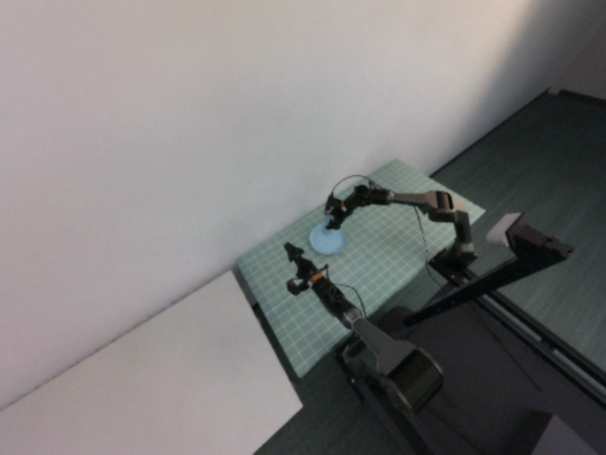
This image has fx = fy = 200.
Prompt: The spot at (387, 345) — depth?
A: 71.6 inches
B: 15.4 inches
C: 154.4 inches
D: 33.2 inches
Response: B

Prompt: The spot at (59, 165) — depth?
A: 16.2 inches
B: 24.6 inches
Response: A

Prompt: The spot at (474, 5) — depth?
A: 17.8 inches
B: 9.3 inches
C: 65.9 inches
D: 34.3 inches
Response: D

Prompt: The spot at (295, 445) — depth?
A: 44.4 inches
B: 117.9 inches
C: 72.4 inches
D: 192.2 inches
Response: A

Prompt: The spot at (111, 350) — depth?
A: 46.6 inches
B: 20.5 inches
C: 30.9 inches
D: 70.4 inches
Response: C

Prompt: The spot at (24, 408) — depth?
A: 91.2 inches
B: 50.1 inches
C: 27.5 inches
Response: C

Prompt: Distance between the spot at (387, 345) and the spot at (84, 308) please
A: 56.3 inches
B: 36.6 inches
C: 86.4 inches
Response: B

